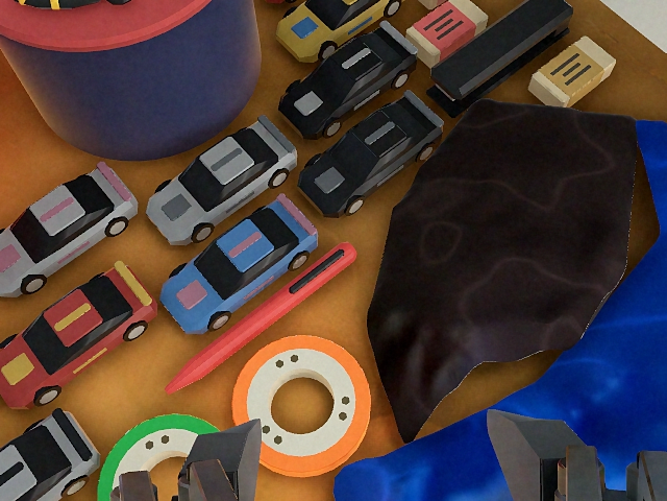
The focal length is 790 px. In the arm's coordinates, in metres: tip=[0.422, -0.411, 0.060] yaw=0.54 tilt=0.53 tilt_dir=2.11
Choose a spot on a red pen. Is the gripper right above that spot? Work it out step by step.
Red pen: at (253, 321)
Where the gripper would land: (368, 461)
Error right in the image ≈ -0.043 m
Error up in the image ≈ 0.057 m
Image right, in the arm's axes = (cos(yaw), sin(yaw)) = (cos(0.54), sin(0.54)) = (0.858, 0.514)
Image up, in the arm's axes = (-sin(yaw), cos(yaw)) = (-0.514, 0.858)
Move = error right × image right + error up × image up = -0.043 × (0.858, 0.514) + 0.057 × (-0.514, 0.858) = (-0.066, 0.027) m
Target = tip + move = (0.422, -0.411) + (-0.066, 0.027) = (0.356, -0.384) m
Length of the move = √((-0.066)² + 0.027²) = 0.071 m
Lined up (within 0.02 m)? 0.071 ≥ 0.02, so no
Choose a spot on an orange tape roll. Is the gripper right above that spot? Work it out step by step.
Orange tape roll: at (253, 384)
Where the gripper would land: (368, 461)
Error right in the image ≈ -0.042 m
Error up in the image ≈ 0.031 m
Image right, in the arm's axes = (cos(yaw), sin(yaw)) = (cos(0.54), sin(0.54)) = (0.858, 0.514)
Image up, in the arm's axes = (-sin(yaw), cos(yaw)) = (-0.514, 0.858)
Move = error right × image right + error up × image up = -0.042 × (0.858, 0.514) + 0.031 × (-0.514, 0.858) = (-0.052, 0.005) m
Target = tip + move = (0.422, -0.411) + (-0.052, 0.005) = (0.370, -0.406) m
Length of the move = √((-0.052)² + 0.005²) = 0.052 m
Lined up (within 0.02 m)? 0.052 ≥ 0.02, so no
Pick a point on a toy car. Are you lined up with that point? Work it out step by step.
Toy car: at (82, 218)
Where the gripper would land: (368, 461)
Error right in the image ≈ -0.112 m
Error up in the image ≈ 0.102 m
Image right, in the arm's axes = (cos(yaw), sin(yaw)) = (cos(0.54), sin(0.54)) = (0.858, 0.514)
Image up, in the arm's axes = (-sin(yaw), cos(yaw)) = (-0.514, 0.858)
Move = error right × image right + error up × image up = -0.112 × (0.858, 0.514) + 0.102 × (-0.514, 0.858) = (-0.149, 0.030) m
Target = tip + move = (0.422, -0.411) + (-0.149, 0.030) = (0.273, -0.381) m
Length of the move = √((-0.149)² + 0.030²) = 0.152 m
Lined up (within 0.02 m)? 0.152 ≥ 0.02, so no
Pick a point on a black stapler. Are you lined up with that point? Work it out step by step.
Black stapler: at (537, 21)
Where the gripper would land: (368, 461)
Error right in the image ≈ 0.088 m
Error up in the image ≈ 0.192 m
Image right, in the arm's axes = (cos(yaw), sin(yaw)) = (cos(0.54), sin(0.54)) = (0.858, 0.514)
Image up, in the arm's axes = (-sin(yaw), cos(yaw)) = (-0.514, 0.858)
Move = error right × image right + error up × image up = 0.088 × (0.858, 0.514) + 0.192 × (-0.514, 0.858) = (-0.023, 0.210) m
Target = tip + move = (0.422, -0.411) + (-0.023, 0.210) = (0.399, -0.201) m
Length of the move = √((-0.023)² + 0.210²) = 0.211 m
Lined up (within 0.02 m)? 0.211 ≥ 0.02, so no
